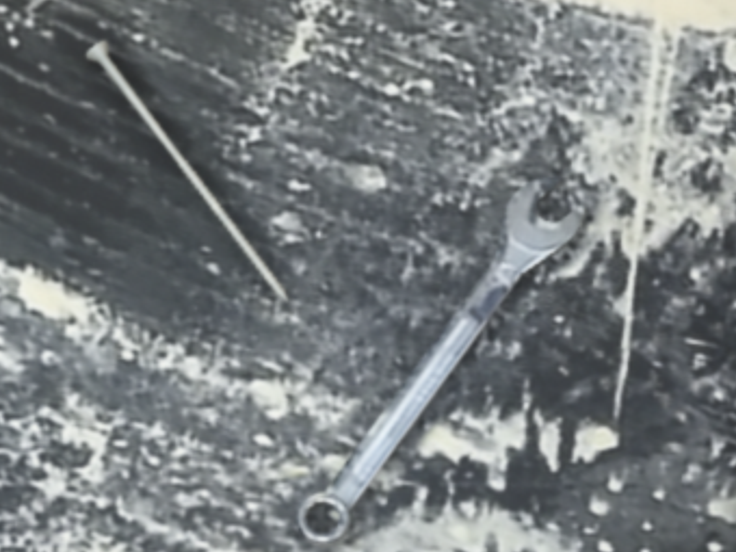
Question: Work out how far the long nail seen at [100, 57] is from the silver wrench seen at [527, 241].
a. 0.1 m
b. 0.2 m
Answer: b

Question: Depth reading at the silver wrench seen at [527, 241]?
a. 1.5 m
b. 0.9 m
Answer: a

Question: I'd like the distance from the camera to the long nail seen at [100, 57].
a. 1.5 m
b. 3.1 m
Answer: a

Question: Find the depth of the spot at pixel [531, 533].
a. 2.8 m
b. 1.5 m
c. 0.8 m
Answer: b

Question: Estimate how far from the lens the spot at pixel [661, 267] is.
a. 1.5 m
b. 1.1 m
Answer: a

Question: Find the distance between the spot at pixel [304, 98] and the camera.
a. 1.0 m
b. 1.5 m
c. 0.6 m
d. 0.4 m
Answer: b

